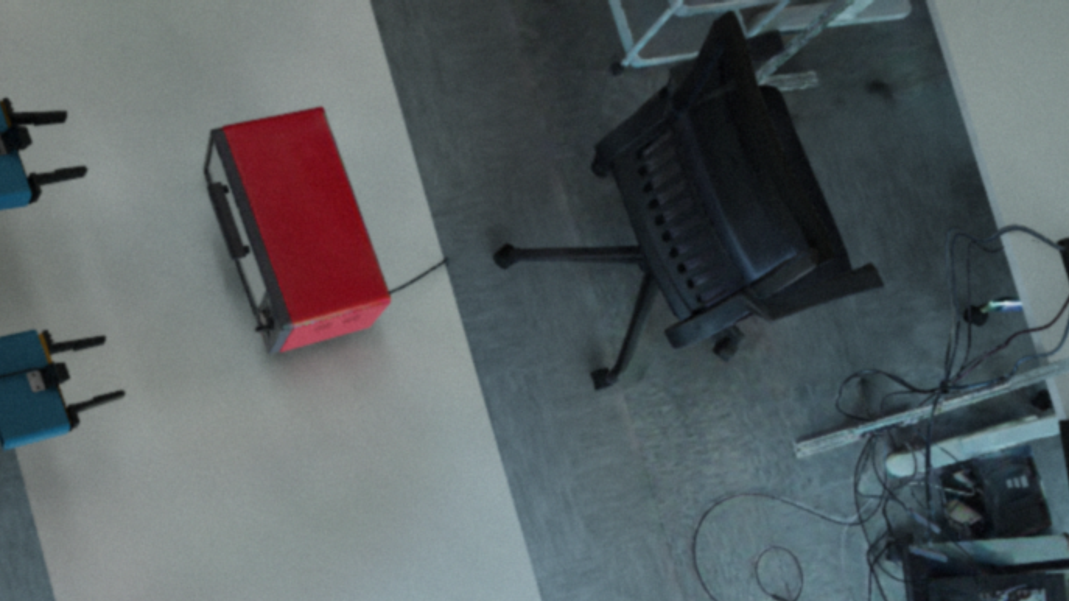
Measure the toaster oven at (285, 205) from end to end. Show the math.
Real size ≈ 35.6 cm
Edges: (255, 120), (331, 337)
Size in the image = √((331 - 255)² + (337 - 120)²) = 230 px
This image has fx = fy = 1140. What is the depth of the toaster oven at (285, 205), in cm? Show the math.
Depth = focal length × real size / size in the image = 1140 × 35.6 / 230 = 176.5 cm
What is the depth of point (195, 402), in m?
1.877
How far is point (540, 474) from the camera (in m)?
2.855
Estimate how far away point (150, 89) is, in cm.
192.6
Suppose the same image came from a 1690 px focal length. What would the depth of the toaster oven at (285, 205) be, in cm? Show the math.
Depth = focal length × real size / size in the image = 1690 × 35.6 / 230 = 261.6 cm
